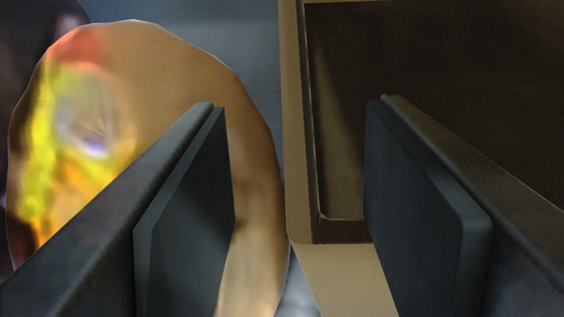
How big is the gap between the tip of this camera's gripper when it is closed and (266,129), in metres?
0.047

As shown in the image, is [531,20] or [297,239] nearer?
[297,239]

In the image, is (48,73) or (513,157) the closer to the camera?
(48,73)

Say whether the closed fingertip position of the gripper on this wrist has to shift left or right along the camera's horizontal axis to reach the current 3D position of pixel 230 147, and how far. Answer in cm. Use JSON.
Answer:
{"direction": "left", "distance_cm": 2.0}

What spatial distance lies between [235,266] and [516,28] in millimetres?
197

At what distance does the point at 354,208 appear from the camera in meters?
0.171

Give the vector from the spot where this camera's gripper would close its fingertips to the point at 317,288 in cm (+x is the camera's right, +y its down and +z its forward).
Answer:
(0.6, 3.5, 1.9)

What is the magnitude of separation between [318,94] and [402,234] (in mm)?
145

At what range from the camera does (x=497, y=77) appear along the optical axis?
0.660 feet

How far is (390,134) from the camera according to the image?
6.6cm

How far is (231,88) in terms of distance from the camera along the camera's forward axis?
136 mm

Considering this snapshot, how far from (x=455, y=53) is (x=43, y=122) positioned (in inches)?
7.50

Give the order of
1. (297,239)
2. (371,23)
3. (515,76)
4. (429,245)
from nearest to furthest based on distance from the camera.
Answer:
(429,245)
(297,239)
(515,76)
(371,23)

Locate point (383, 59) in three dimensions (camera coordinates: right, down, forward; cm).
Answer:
(5.3, -5.2, 20.9)

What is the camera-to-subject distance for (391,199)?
67 millimetres

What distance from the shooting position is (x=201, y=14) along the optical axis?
233 mm

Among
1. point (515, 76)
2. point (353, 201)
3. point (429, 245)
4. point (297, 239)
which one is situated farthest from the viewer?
point (515, 76)

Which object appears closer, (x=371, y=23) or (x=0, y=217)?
(x=0, y=217)

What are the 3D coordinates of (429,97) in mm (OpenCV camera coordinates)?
(72, -30, 197)

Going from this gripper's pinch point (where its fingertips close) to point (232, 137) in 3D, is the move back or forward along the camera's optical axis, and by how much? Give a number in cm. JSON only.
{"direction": "forward", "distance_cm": 3.6}

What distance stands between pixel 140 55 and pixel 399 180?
10.6 centimetres

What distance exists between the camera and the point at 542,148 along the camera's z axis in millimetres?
182

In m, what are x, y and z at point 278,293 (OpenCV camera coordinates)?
(-0.001, 0.049, 0.144)

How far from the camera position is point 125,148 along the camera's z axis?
5.03 inches

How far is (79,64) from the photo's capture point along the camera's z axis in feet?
0.436

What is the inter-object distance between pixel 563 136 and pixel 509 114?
24 millimetres
